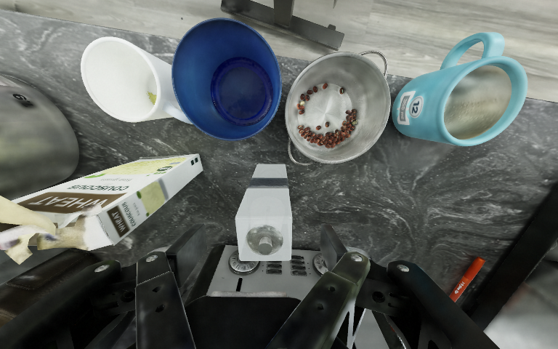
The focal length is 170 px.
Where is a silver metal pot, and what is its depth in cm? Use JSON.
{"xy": [375, 109], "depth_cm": 21.9}
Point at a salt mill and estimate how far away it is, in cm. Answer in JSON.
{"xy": [269, 205], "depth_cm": 15.3}
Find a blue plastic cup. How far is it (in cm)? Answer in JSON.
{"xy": [236, 92], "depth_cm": 18.6}
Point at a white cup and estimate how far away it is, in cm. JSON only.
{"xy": [114, 72], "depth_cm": 18.5}
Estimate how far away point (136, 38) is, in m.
0.219
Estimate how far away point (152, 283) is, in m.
0.062
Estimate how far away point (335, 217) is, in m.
0.312
